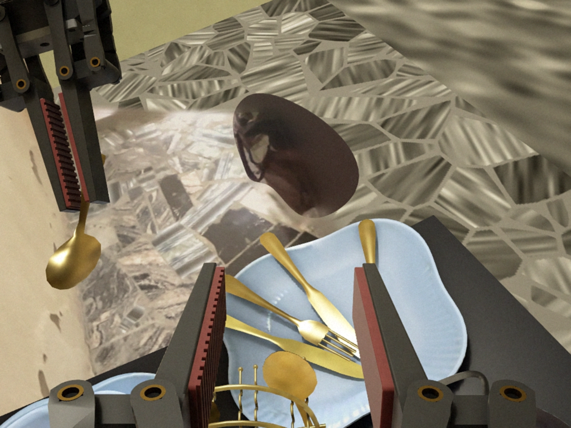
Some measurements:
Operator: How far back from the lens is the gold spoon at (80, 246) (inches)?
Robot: 14.0 in
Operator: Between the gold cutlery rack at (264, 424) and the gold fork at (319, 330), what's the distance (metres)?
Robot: 0.293 m
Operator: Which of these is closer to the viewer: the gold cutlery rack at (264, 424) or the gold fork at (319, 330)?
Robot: the gold cutlery rack
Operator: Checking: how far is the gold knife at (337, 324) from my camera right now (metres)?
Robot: 0.667 m
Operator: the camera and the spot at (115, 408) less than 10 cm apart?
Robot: no
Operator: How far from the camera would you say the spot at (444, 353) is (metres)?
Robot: 0.615 m
